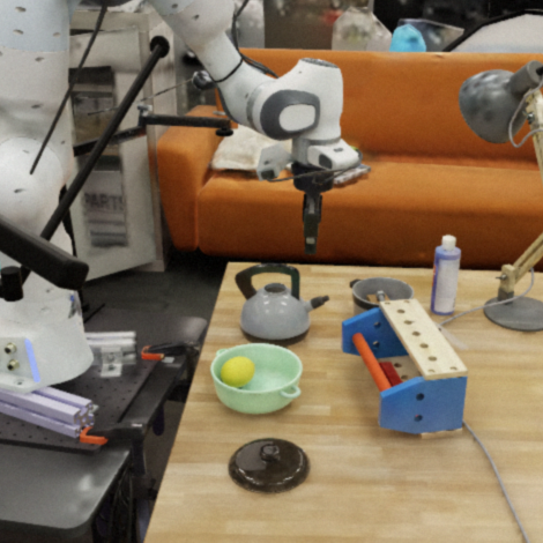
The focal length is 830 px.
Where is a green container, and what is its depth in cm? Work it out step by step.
Position in the image: (284, 373)
Edge pixels: (212, 378), (300, 378)
Size in pixels = 300 - 212 = 88 px
Real size ≈ 14.5 cm
Distance from the camera = focal length * real size / size in pixels = 830 * 14.5 / 88 = 136.8 cm
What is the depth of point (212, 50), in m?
1.388
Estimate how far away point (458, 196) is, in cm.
338.4
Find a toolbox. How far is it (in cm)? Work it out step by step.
Position in the image: (422, 402)
Edge pixels: (377, 389), (453, 351)
Size in pixels = sqrt((453 - 377)^2 + (389 - 351)^2) = 85 px
Real size ≈ 13.7 cm
Distance from the camera = focal length * real size / size in pixels = 830 * 13.7 / 85 = 133.8 cm
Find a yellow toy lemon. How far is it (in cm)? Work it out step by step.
Position in the image: (239, 369)
Edge pixels: (220, 372), (254, 372)
Size in pixels = 254 - 220 = 34 px
Real size ≈ 5.7 cm
Distance from the camera = focal length * real size / size in pixels = 830 * 5.7 / 34 = 139.1 cm
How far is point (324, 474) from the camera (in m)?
1.246
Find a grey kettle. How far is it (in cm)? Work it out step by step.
Position in the image: (282, 305)
Edge pixels: (242, 305), (322, 305)
Size in pixels = 322 - 242 = 80 px
Real size ≈ 15.2 cm
Distance from the camera = focal length * real size / size in pixels = 830 * 15.2 / 80 = 157.7 cm
